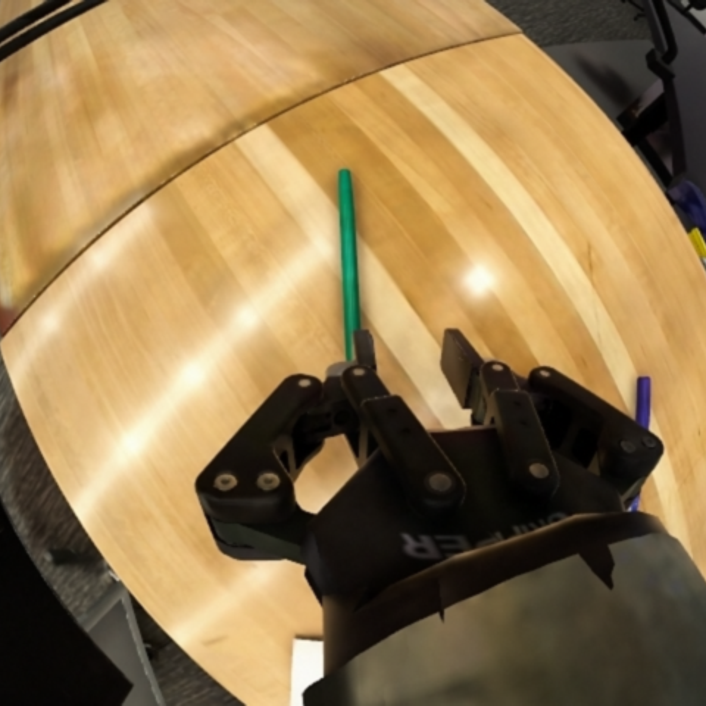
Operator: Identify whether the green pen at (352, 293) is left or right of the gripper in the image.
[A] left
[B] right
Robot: A
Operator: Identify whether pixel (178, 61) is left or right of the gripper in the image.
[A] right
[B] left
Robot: B
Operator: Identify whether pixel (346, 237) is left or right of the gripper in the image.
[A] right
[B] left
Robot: B
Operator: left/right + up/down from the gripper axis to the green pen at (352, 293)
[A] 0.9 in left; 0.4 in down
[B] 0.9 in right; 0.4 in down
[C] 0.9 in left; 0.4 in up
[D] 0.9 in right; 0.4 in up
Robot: C
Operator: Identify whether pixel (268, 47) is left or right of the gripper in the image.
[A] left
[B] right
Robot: A
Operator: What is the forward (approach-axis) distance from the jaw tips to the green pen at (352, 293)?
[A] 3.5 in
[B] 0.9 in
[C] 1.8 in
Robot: C
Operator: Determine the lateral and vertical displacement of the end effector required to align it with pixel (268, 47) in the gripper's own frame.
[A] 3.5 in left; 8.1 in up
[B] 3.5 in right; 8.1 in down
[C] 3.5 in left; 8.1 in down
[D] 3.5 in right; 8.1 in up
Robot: A
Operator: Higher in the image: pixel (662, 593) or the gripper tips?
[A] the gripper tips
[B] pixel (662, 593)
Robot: A
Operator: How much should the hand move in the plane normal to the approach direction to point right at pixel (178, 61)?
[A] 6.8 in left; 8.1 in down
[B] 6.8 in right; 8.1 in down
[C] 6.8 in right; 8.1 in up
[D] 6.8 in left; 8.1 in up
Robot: D
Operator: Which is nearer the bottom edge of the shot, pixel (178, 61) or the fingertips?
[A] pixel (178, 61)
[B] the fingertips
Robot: B
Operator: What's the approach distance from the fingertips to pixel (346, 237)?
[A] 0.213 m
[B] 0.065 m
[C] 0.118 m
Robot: B
